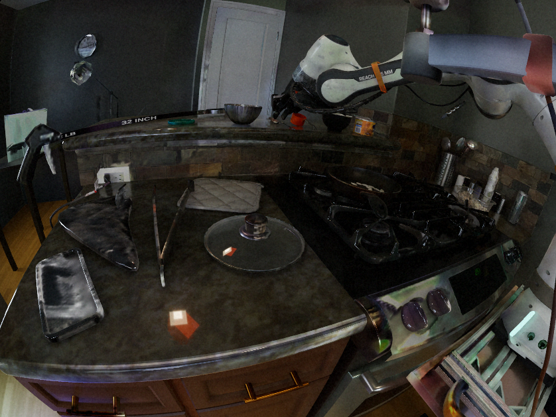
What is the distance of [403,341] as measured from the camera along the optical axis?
1.056ft

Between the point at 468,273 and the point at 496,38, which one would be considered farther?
the point at 468,273

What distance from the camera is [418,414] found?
0.802 m

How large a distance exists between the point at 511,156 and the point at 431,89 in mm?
514

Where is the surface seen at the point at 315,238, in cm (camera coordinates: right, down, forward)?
(7.7, 6.3, 50.9)

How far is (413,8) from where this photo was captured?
732mm

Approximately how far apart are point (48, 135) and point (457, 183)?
5.343 ft

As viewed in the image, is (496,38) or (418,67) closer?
(496,38)

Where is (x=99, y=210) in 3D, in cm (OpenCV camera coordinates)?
(-39.8, 0.0, 46.1)

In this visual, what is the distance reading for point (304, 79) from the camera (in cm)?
64.2

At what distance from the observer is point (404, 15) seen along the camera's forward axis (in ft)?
2.519

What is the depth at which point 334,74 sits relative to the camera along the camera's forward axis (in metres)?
0.523

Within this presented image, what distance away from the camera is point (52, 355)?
181 mm

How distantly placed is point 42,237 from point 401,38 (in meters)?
2.460

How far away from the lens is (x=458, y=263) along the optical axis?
465mm

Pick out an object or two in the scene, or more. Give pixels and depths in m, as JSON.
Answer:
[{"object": "stove grate", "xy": [420, 246], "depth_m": 0.467}, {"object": "frying pan", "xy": [391, 187], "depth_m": 0.646}, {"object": "glass pan lid", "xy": [229, 242], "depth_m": 0.430}]

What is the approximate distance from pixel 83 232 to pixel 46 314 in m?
0.192

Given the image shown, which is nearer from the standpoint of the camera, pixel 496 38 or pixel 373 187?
pixel 496 38
